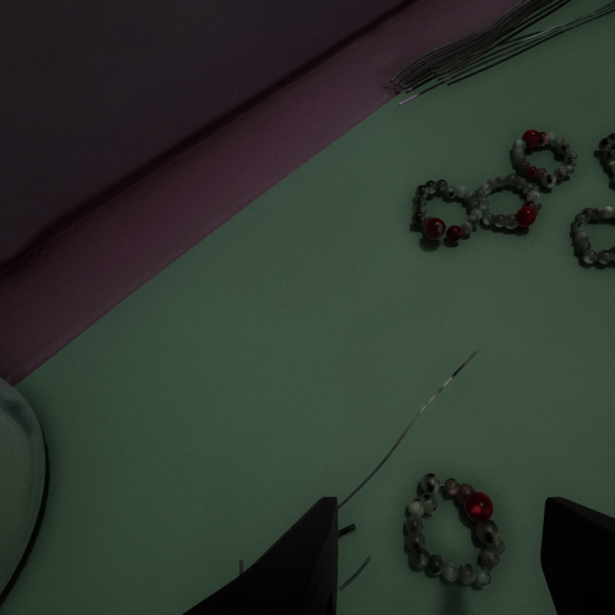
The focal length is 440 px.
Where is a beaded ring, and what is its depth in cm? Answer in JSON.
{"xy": [476, 508], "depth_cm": 11.6}
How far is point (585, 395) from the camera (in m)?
0.14
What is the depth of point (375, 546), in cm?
12.0
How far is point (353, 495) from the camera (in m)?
0.12
